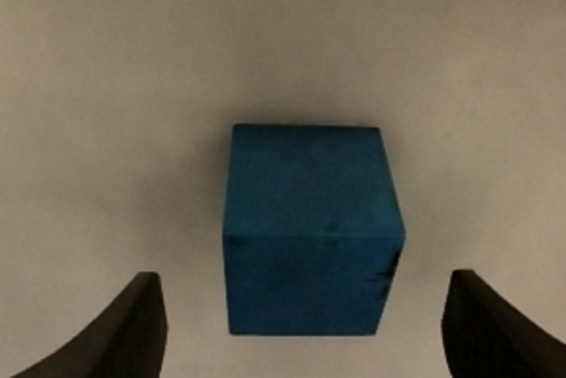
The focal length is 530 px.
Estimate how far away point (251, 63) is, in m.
0.158
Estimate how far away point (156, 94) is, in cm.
16.5
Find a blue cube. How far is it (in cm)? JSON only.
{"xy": [320, 206], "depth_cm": 14.5}
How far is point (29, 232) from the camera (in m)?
0.210
